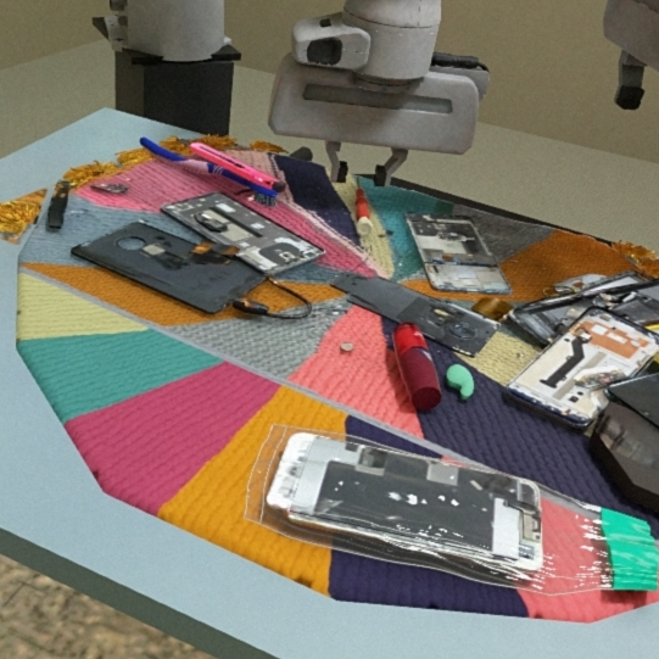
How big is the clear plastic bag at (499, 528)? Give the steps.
Actual span ≈ 25.1 cm
Endpoints: (252, 471), (658, 565)
Apparent span = √((658 - 252)² + (565 - 471)²) = 417 px
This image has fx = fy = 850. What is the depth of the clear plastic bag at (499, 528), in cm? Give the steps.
Depth = focal length × actual span / apparent span = 850 × 25.1 / 417 = 51.2 cm
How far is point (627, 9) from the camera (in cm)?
72.0
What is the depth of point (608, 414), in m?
0.622
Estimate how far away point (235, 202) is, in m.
0.872
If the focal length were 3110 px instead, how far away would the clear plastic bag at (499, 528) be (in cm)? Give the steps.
Depth = focal length × actual span / apparent span = 3110 × 25.1 / 417 = 187.2 cm
